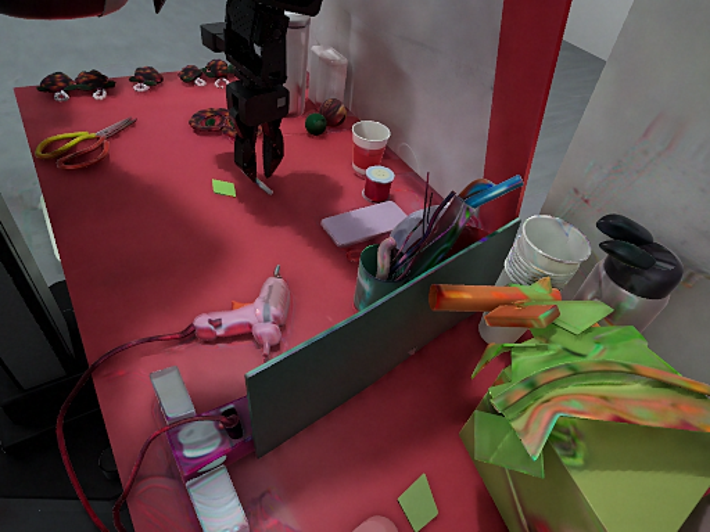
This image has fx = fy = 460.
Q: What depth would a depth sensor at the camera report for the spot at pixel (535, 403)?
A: 37.2 centimeters
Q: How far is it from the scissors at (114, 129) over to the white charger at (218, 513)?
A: 72.7 centimeters
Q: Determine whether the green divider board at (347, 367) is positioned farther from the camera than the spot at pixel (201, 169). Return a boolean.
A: false
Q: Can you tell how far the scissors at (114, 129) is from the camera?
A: 85.8 centimeters
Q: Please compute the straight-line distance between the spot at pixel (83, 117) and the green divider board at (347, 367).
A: 76.4 centimeters
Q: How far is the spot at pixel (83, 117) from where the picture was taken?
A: 89.1 centimeters
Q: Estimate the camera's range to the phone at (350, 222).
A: 76.4 centimeters
